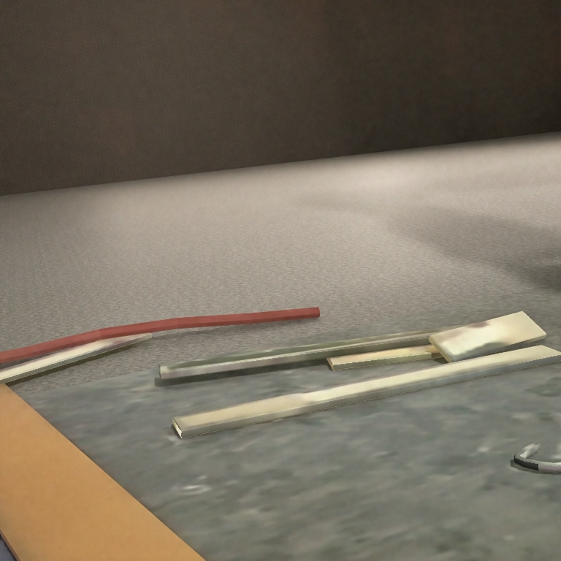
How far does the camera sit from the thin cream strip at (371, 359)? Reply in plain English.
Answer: 54.7 centimetres from the camera.
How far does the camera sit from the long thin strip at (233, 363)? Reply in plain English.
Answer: 54.8 centimetres from the camera.
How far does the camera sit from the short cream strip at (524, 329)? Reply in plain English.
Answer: 57.1 centimetres from the camera.
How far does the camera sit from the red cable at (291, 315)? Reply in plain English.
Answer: 68.4 centimetres from the camera.
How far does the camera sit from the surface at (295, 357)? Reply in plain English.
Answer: 55.4 centimetres from the camera.
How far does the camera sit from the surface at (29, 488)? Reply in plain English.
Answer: 39.6 centimetres from the camera.
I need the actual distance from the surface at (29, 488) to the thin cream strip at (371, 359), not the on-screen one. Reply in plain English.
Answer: ~24.0 centimetres
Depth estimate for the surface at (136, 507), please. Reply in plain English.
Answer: Maybe 36.5 centimetres.
